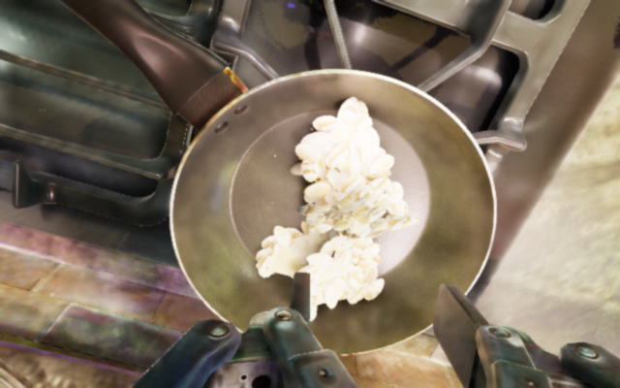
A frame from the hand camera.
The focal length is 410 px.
Prompt: Camera distance of pixel x=14, y=172? [centimeters] Leave out the unit.
Response: 28.5

Prompt: Camera distance of the gas stove grate near x=49, y=191? [centimeters] Leave out the unit.
Response: 32.0

Prompt: Camera distance of pixel x=177, y=188? [centimeters] Leave out the unit.
Response: 24.2

Prompt: Camera distance of pixel x=533, y=285? [centimeters] Leave out the unit.
Response: 38.9

Prompt: Camera distance of pixel x=170, y=350? [centimeters] Leave out the unit.
Response: 9.9

Prompt: Camera distance of pixel x=255, y=15? [centimeters] Leave out the unit.
Response: 29.1

Prompt: Can you tell me whether pixel x=409, y=95 or pixel x=609, y=301 is closer to the camera?
Response: pixel x=409, y=95

